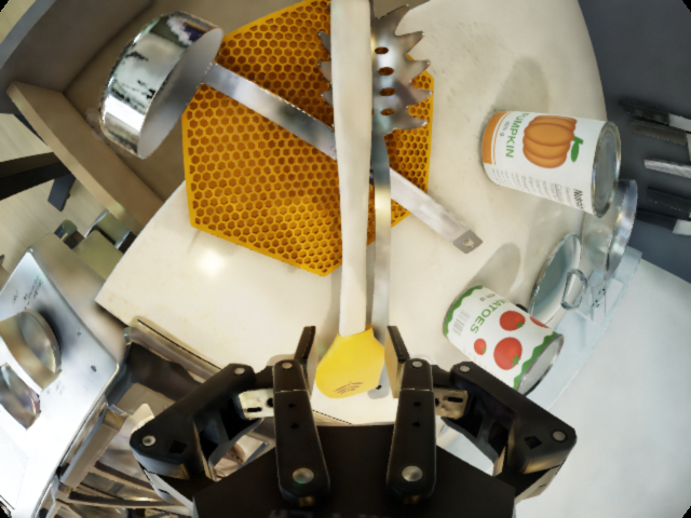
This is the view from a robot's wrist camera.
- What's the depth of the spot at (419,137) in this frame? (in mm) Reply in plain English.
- The distance between the lens and the spot at (419,137) is 197 millimeters.
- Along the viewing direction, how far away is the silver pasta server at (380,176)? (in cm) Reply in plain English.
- In camera coordinates, the silver pasta server at (380,176) has a depth of 16.0 centimeters.
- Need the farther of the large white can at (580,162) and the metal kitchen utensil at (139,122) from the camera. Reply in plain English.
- Seen from the camera, of the large white can at (580,162) and the metal kitchen utensil at (139,122) the further one is the large white can.
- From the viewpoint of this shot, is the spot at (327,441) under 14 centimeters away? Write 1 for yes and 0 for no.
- 1
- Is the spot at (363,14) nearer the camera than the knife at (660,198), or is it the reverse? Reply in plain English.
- Of the spot at (363,14) and the knife at (660,198), nearest the camera position is the spot at (363,14).
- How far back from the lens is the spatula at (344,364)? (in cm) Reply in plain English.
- In camera coordinates, the spatula at (344,364) has a depth of 22.2 centimeters.
